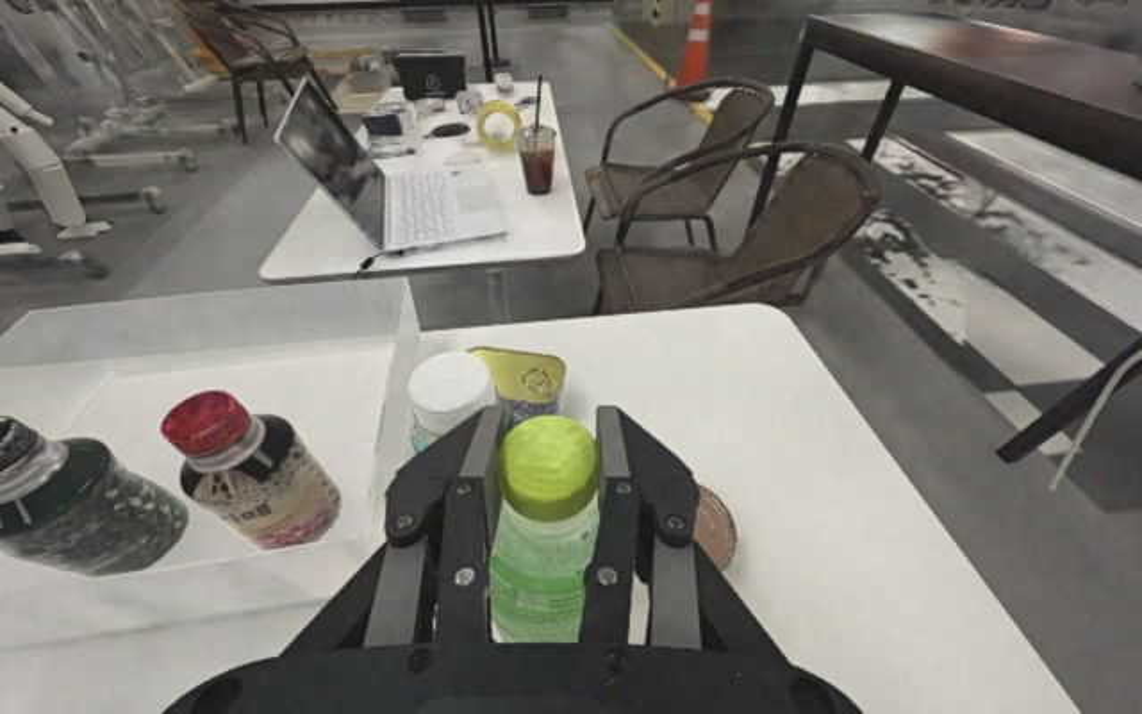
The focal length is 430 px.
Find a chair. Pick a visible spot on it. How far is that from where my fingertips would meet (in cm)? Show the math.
Where the fingertips would meet: pixel (551, 441), depth ≈ 14.5 cm
Chair: pixel (675, 273), depth ≈ 124.4 cm
Ahead = object depth - fingertip depth = 124.4 - 14.5 = 109.9 cm
Right of the fingertips ≈ 30.6 cm
Down from the fingertips ≈ -26.6 cm
Total distance = √(ahead² + right² + down²) = √(109.9² + 30.6² + (-26.6)²) = 117.1 cm
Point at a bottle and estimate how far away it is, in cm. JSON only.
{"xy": [252, 488], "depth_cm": 26.0}
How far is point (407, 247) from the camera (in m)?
0.807
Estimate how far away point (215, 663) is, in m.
0.278
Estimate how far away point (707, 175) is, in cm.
162.1
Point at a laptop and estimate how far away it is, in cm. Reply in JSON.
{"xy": [411, 204], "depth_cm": 92.6}
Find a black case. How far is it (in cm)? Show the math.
Position in the image: (411, 70)
Edges: (399, 77), (465, 75)
Span in the image = √((465 - 399)² + (77 - 75)²) = 66 px
Actual span ≈ 21.6 cm
Depth = focal length × actual span / span in the image = 430 × 21.6 / 66 = 140.7 cm
